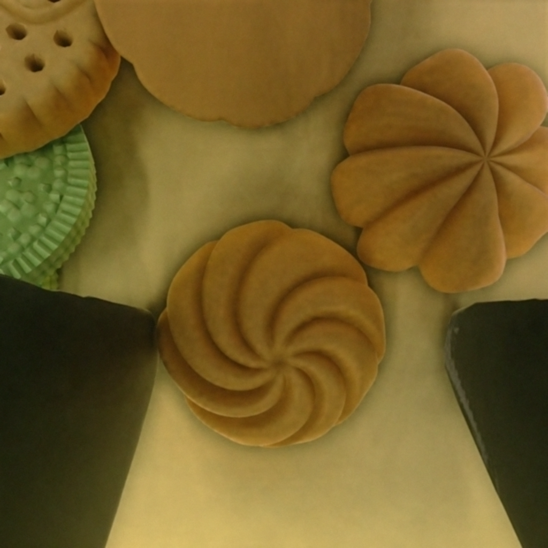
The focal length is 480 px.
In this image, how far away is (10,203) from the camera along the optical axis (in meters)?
0.075

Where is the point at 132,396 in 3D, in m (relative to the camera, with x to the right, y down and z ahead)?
(-0.023, 0.020, 0.076)

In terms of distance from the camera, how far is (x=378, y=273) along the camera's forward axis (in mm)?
93

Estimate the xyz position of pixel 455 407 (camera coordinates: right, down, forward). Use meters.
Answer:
(0.037, 0.027, 0.096)

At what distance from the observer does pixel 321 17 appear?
7.3 centimetres

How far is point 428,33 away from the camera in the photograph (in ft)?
0.293

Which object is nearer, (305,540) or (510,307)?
(510,307)

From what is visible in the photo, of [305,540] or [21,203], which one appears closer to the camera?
[21,203]

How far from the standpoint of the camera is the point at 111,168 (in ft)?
0.295

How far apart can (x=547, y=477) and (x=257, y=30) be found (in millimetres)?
74

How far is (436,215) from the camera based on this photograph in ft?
0.260

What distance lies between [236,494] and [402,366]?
0.139ft

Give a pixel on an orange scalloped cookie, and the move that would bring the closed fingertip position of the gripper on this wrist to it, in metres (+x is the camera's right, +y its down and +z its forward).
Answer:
[297,368], offset (-0.001, 0.009, -0.010)

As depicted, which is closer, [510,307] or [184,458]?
[510,307]

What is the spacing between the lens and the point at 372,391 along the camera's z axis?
96 millimetres

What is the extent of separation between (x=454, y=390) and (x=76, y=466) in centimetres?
6.4

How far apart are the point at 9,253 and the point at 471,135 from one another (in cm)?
7.5

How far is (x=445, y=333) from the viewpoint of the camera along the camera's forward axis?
95 mm
